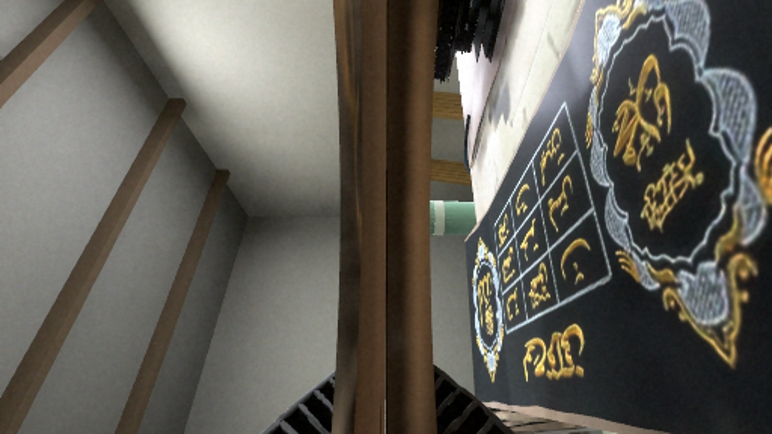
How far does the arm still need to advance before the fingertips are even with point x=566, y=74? 234mm
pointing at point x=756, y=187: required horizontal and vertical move right by 122mm / up by 38mm
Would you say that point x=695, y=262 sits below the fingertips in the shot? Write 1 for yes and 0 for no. 0
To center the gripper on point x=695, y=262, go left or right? right
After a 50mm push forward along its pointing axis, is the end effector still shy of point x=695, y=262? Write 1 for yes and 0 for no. 1
